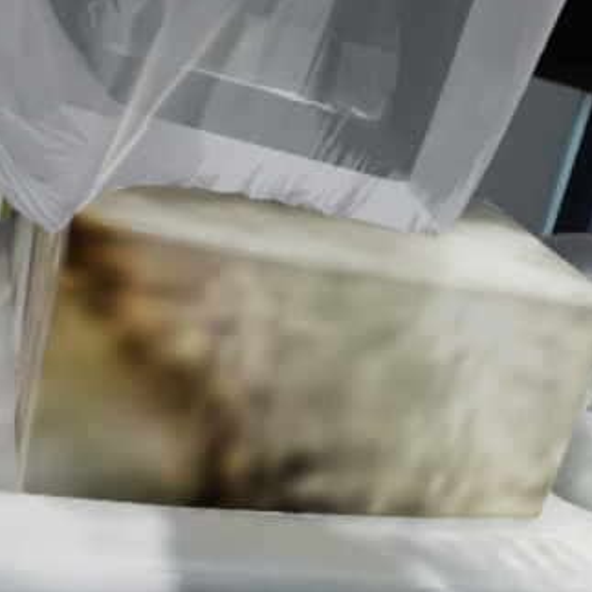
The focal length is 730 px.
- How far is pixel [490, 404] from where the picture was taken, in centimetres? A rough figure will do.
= 19
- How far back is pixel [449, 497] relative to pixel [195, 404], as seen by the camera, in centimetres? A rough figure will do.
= 3
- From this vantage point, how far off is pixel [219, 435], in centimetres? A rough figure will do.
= 17
